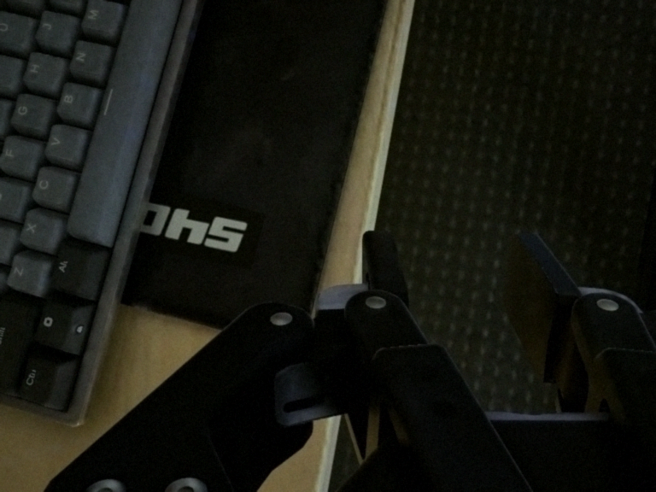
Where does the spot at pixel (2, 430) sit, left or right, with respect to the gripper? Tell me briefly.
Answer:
Hmm, left.
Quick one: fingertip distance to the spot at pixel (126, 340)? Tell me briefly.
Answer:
Distance is 17.8 cm.
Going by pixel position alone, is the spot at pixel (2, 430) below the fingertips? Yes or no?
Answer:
Yes.
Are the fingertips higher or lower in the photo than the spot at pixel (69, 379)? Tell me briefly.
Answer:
The fingertips are higher in the photo.
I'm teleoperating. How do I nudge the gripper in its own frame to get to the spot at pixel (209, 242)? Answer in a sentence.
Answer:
It's 8.4 cm left, 4.1 cm down and 11.0 cm forward in the gripper's frame.
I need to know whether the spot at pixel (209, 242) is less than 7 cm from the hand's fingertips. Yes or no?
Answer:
No
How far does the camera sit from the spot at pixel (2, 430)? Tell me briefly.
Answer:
Estimated at 30.3 cm.
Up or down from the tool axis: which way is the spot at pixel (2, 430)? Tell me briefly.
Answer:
Go down.
